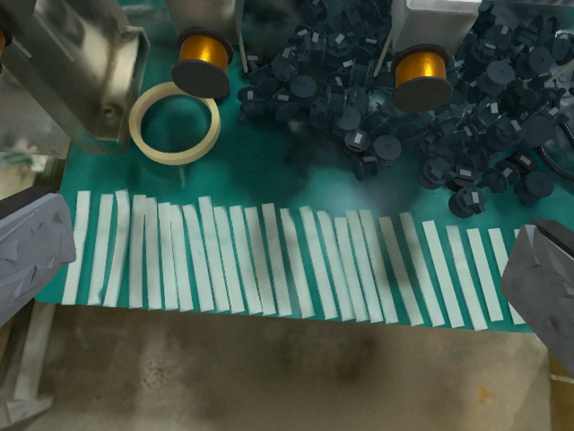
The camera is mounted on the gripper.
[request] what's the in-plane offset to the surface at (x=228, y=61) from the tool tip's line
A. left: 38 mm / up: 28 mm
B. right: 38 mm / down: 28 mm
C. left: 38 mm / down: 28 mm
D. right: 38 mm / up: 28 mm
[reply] A
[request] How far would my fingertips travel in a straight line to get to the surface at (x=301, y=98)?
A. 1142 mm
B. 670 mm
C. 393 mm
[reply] C
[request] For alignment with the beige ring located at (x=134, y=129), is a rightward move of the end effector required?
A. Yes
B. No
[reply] B
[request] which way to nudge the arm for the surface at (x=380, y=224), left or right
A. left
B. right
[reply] B
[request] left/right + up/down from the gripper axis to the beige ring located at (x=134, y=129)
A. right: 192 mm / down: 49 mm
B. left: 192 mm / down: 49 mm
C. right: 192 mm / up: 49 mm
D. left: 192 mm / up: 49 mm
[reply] B
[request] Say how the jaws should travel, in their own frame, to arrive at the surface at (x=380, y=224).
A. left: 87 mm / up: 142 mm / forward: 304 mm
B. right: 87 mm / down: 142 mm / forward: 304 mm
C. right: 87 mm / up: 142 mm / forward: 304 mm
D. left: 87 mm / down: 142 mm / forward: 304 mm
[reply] B
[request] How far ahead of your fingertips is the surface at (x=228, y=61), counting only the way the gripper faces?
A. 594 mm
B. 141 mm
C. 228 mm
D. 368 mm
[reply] B
